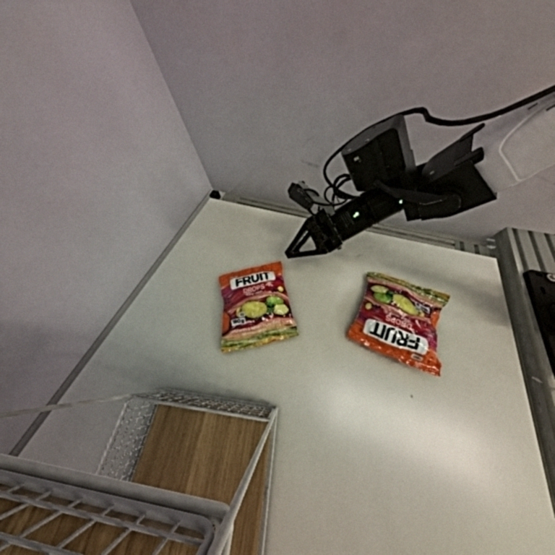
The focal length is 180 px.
From where this photo was taken, how far away is the white wire shelf near (135,497)?
1. 0.7 in 2. 1.5 in 3. 0.4 in 4. 2.9 in
4
Range to pixel (485,172)?
1. 7.2 in 2. 4.6 in
1
Tell me the distance from the viewpoint to pixel (71,517).
1. 2.7 in 2. 4.6 in
1
Where along the depth axis is pixel (54,541), counting from the camera?
1. 2.6 in 2. 7.1 in 3. 4.3 in
1
I need to know which of pixel (457,316) and pixel (447,53) is farther from the camera.
1. pixel (457,316) 2. pixel (447,53)
1
How much distance separates the camera from pixel (444,37)?
1. 35.0 in 2. 17.6 in 3. 69.6 in 4. 8.9 in
4
